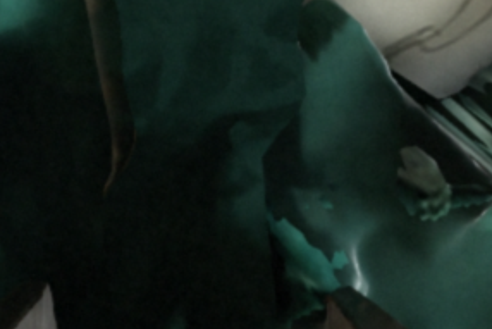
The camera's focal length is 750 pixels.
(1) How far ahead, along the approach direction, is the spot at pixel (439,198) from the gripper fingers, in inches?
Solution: 0.4 in.
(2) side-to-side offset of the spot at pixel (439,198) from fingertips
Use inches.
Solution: Right 2.0 in.
